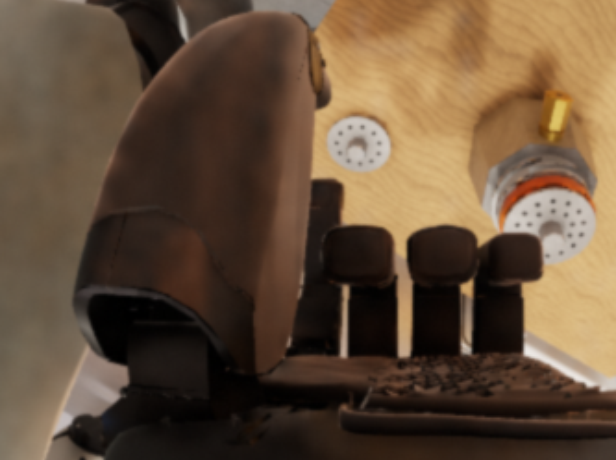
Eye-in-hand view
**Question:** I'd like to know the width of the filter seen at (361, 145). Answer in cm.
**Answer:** Approx. 4.1 centimeters.

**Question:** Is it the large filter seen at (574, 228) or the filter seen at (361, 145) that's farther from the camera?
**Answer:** The filter.

